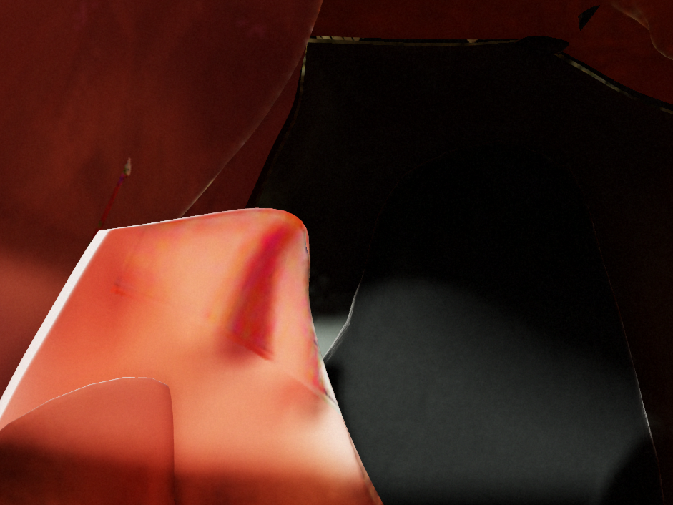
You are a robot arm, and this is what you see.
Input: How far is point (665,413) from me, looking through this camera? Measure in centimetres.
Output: about 19.8 centimetres
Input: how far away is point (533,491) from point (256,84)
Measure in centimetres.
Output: about 16.5 centimetres
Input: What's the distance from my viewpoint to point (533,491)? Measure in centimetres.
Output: about 15.8 centimetres
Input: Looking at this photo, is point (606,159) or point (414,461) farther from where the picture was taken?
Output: point (606,159)
